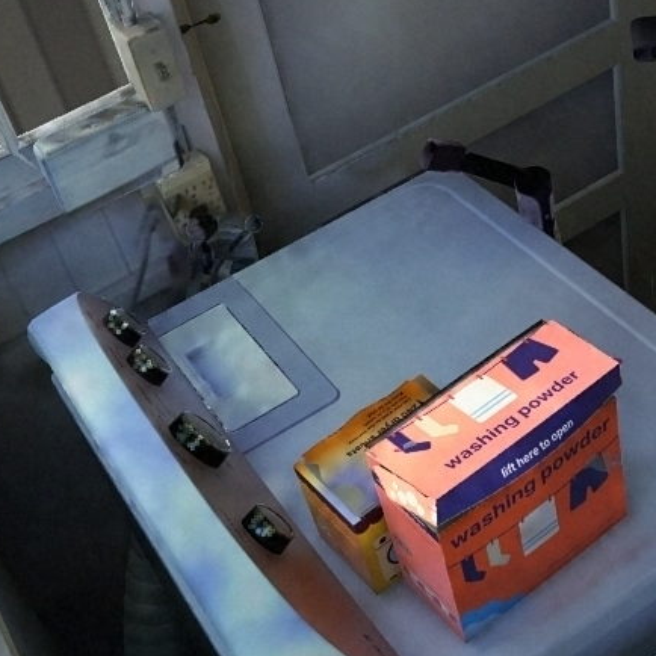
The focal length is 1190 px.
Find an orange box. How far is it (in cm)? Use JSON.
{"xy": [446, 499], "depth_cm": 101.7}
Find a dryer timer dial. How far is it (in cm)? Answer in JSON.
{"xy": [209, 445], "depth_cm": 124.1}
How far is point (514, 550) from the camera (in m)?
1.135
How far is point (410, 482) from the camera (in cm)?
103.6
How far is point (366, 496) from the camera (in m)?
1.159
